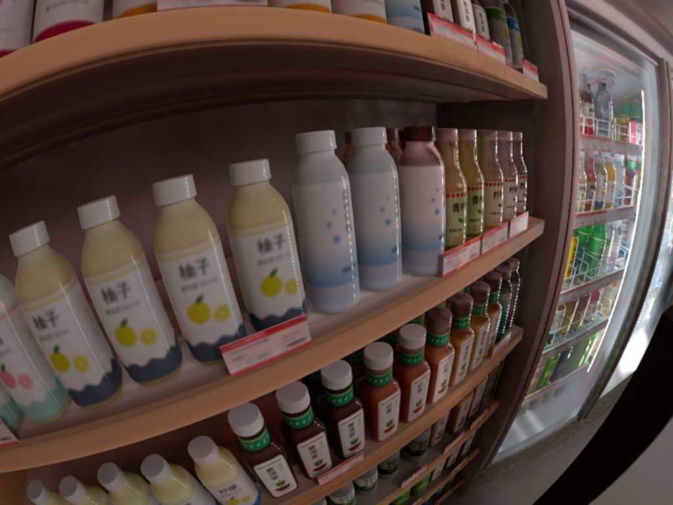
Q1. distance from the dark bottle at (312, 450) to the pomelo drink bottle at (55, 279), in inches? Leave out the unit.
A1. 15.1

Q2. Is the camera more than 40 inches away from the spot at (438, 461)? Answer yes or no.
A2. No.

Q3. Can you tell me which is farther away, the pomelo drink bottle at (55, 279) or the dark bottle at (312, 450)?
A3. dark bottle

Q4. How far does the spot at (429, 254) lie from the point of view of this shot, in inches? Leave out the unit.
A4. 15.0

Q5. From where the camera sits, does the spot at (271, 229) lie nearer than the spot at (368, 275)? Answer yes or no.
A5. Yes.

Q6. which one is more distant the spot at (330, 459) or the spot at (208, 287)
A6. spot at (330, 459)

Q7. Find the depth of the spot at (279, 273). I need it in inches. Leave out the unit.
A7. 10.9

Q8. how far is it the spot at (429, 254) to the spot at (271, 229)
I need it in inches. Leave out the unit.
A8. 8.6

